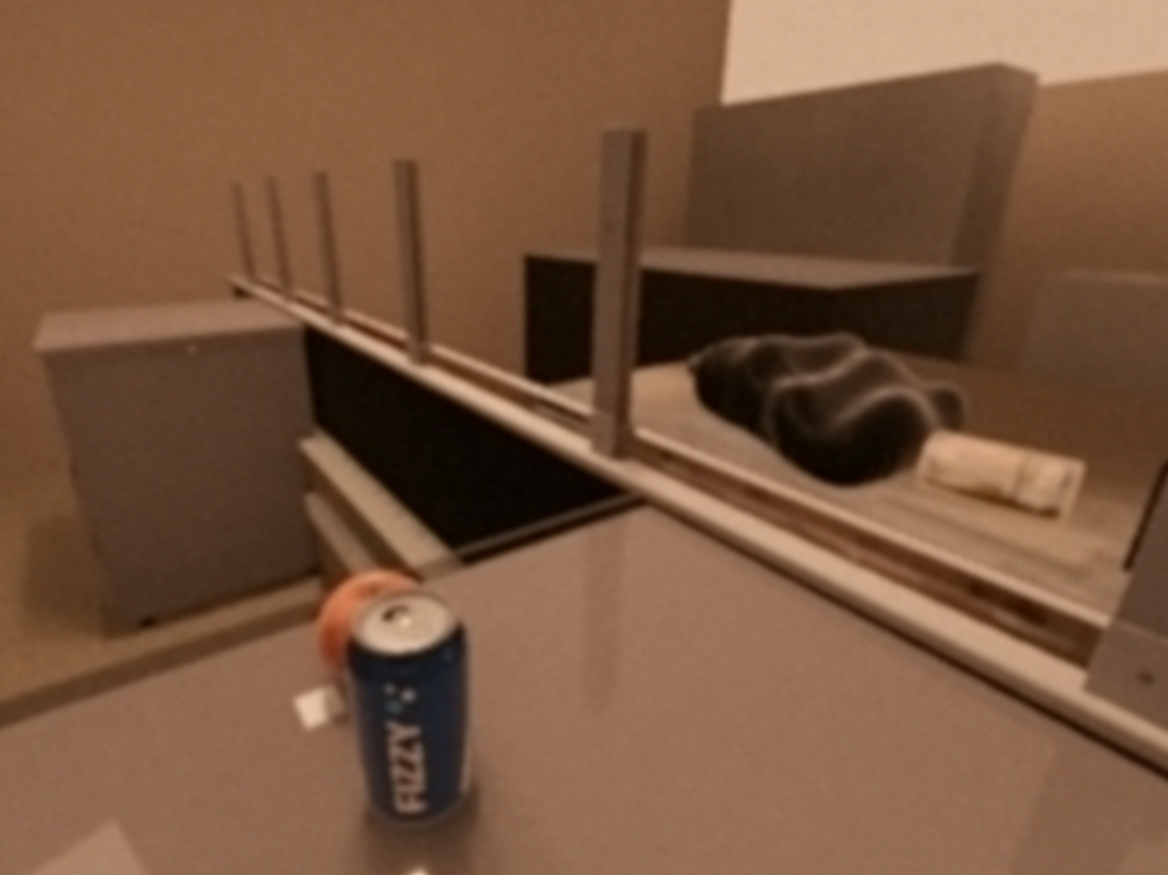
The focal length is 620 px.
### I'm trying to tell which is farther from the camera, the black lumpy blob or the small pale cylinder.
That would be the black lumpy blob.

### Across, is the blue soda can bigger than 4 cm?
Yes

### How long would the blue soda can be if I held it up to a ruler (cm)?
12.7 cm, roughly.

